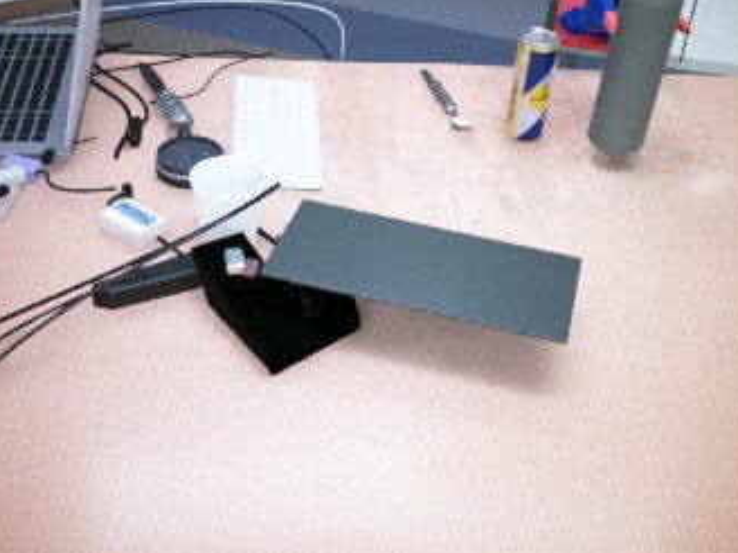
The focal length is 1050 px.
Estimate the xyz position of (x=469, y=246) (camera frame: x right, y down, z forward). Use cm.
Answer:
(10.2, -3.1, 107.2)

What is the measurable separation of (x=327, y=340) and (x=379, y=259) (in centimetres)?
9.5

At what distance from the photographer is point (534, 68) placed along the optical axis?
1.312 meters

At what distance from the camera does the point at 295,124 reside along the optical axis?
1.371 m

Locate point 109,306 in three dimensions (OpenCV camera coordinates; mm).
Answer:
(-262, 31, 1058)

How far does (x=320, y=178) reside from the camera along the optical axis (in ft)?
4.195

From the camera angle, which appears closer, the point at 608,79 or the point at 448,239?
the point at 448,239

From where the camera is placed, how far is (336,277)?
1014 mm

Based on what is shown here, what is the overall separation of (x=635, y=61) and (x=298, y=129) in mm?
432

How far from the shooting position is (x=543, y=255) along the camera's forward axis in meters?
1.069

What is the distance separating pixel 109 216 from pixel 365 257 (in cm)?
30.7

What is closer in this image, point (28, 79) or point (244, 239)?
point (244, 239)

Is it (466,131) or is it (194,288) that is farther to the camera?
(466,131)

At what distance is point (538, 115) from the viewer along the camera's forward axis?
1356 millimetres

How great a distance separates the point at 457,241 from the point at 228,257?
0.237m

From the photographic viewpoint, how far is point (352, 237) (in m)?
1.069

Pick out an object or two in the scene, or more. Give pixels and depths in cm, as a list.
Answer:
- yellow can (534,109): 134.7 cm
- small white box (129,216): 115.7 cm
- dark grey bottle (646,64): 124.6 cm

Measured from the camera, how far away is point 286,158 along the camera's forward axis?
1303mm
